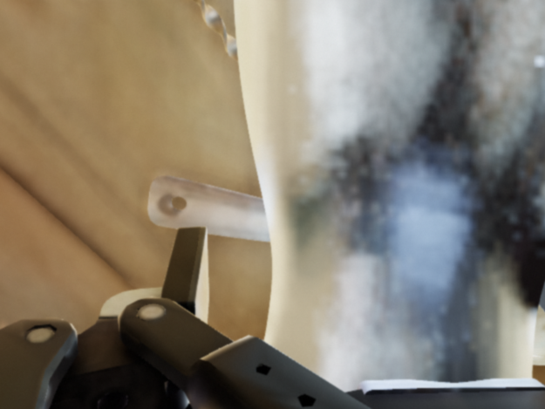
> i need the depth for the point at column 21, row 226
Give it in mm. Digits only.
178
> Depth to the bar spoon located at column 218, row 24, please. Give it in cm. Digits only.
17.0
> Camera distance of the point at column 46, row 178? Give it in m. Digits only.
0.190
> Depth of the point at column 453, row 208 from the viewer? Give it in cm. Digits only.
11.2
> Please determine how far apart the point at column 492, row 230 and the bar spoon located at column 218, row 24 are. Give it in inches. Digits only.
3.7
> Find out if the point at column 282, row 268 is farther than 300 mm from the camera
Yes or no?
No.
